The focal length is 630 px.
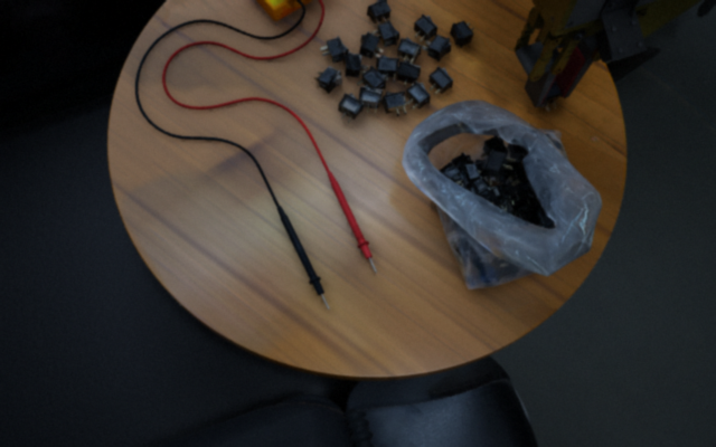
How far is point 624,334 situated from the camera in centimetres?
108.9

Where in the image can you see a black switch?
(497, 167)

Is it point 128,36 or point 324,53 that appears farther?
point 128,36

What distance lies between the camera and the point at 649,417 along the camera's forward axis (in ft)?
3.406

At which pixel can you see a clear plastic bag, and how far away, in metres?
(502, 249), 0.479 metres

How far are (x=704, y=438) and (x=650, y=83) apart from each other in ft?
2.273

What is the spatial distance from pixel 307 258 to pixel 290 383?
17.1 centimetres

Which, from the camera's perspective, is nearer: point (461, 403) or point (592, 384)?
point (461, 403)

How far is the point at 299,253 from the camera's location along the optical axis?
527mm

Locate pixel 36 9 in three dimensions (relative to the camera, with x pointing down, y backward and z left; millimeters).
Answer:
(-211, -617, 317)

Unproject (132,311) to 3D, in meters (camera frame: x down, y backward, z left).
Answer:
(0.092, -0.652, 0.235)

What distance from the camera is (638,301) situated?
3.648 feet

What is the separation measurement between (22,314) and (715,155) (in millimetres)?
1219

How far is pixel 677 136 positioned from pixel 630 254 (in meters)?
0.282

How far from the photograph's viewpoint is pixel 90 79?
0.752 m

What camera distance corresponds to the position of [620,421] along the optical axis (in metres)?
1.034

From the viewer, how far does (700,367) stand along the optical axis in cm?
107.2

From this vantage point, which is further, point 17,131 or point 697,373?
point 697,373

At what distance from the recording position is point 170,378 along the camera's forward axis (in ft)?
2.061
